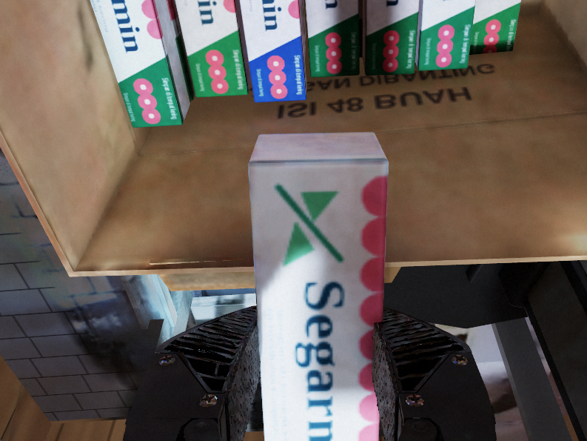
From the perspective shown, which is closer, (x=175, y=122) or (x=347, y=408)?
(x=347, y=408)

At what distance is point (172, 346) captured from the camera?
17.3cm

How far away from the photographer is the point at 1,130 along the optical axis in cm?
27.3

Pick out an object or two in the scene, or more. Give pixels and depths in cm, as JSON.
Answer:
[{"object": "toothpaste box", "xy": [342, 238], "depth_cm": 17.5}]

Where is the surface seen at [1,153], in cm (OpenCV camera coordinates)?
(-65.8, -15.2, 127.6)

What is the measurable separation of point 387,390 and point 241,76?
0.326m

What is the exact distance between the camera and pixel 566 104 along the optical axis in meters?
0.411

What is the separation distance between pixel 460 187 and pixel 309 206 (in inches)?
8.72

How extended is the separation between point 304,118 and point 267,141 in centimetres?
26.2

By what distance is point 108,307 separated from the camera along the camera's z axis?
1.612m

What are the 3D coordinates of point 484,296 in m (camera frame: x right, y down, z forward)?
(0.403, 0.161, 1.139)

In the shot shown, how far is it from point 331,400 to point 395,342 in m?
0.044

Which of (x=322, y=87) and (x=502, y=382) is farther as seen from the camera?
(x=502, y=382)

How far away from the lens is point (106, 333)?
66.47 inches

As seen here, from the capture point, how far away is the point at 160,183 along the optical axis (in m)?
0.402

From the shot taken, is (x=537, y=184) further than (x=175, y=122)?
No

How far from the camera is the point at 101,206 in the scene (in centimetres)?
37.7

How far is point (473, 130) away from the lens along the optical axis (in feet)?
1.319
